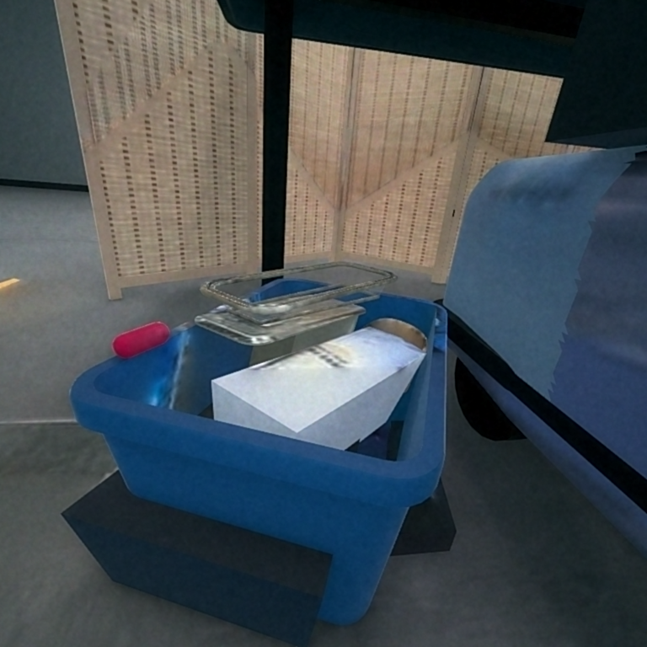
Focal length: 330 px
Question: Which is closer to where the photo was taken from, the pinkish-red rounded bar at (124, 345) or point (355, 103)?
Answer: The pinkish-red rounded bar at (124, 345).

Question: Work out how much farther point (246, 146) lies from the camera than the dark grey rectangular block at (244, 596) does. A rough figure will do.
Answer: 82 centimeters.

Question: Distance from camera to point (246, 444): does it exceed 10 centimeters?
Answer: Yes.

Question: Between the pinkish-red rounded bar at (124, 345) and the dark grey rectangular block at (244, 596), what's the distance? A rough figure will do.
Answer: 21 centimeters.

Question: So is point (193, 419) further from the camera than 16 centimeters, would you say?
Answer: Yes.

